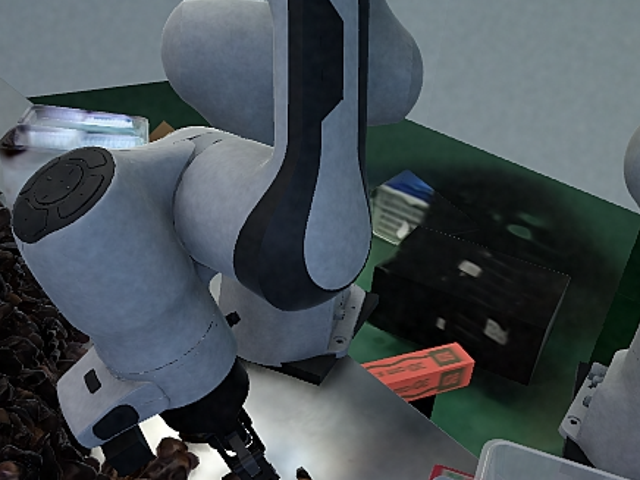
**Question:** I wonder if the point at (106,191) is further away from the camera than the point at (279,430).
1: No
2: Yes
**Answer:** 1

**Question:** Do you think the point at (141,212) or the point at (377,15) is closer to the camera?
1: the point at (377,15)
2: the point at (141,212)
**Answer:** 2

**Question:** How far into the scene is the point at (636,339), counting from the camera?
1: 25.4 inches
2: 39.3 inches
3: 60.7 inches
4: 16.5 inches
**Answer:** 1

**Question:** i need the depth for the point at (306,59)
1: 15.6 inches
2: 24.1 inches
**Answer:** 1

**Question:** Report the depth value at the point at (279,43).
1: 15.9 inches
2: 7.9 inches
**Answer:** 1

